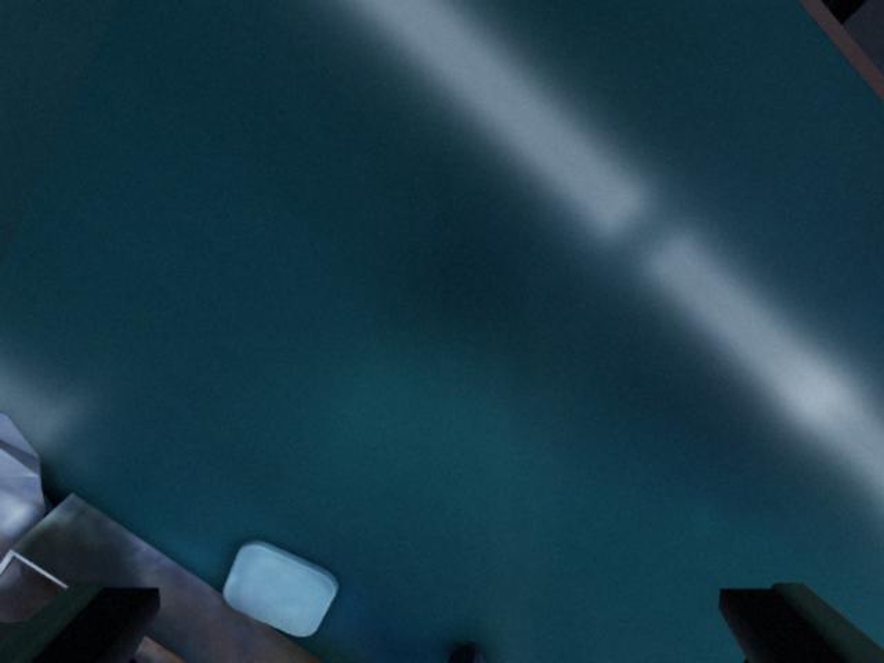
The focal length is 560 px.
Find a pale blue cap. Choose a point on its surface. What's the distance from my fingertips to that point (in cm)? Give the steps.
Where the fingertips would meet: at (439, 594), depth ~ 9.2 cm
Pale blue cap: at (278, 598), depth ~ 35.1 cm
Ahead = object depth - fingertip depth = 35.1 - 9.2 = 25.9 cm
Right of the fingertips ~ -10.2 cm
Down from the fingertips ~ 12.4 cm
Straight-line distance = sqrt(ahead**2 + right**2 + down**2) = sqrt(25.9**2 + (-10.2)**2 + 12.4**2) = 30.5 cm
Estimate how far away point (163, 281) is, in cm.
27.3
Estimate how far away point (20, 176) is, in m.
0.261
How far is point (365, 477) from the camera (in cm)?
30.5
